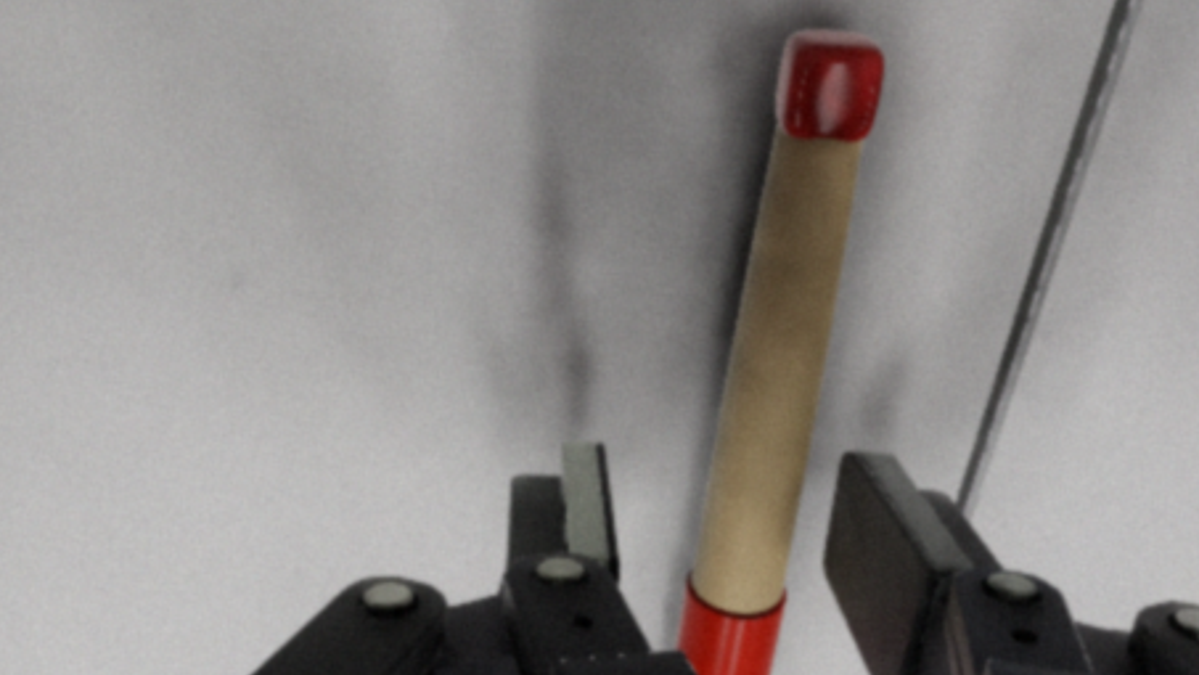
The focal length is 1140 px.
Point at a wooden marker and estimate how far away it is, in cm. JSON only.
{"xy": [808, 96], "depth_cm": 13.7}
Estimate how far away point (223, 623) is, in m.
0.202
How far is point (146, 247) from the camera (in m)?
0.162
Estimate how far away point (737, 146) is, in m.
0.153
